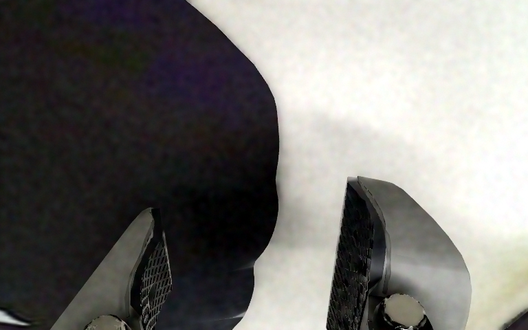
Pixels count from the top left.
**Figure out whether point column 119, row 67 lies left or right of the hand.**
left

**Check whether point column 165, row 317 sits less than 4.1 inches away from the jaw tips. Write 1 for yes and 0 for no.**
1

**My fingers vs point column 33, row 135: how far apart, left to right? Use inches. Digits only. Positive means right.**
-2.5

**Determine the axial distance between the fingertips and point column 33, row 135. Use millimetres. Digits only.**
7

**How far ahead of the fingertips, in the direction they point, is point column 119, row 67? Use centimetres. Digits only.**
0.8

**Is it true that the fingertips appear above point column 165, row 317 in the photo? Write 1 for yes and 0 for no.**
1

